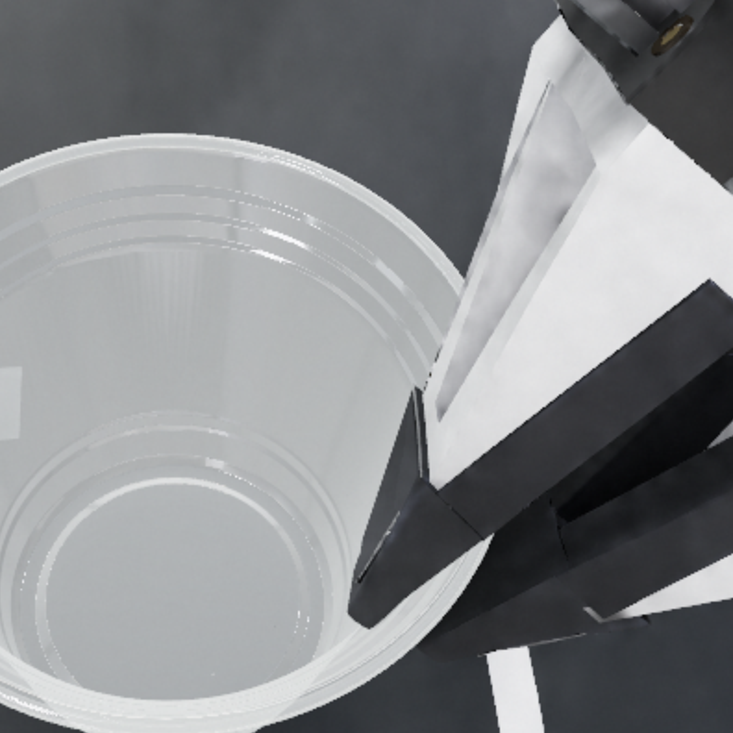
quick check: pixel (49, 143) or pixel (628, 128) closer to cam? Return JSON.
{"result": "pixel (628, 128)"}
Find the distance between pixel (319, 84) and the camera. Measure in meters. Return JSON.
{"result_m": 0.397}
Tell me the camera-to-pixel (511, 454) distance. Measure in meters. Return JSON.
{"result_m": 0.181}
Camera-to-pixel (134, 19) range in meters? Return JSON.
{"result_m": 0.403}
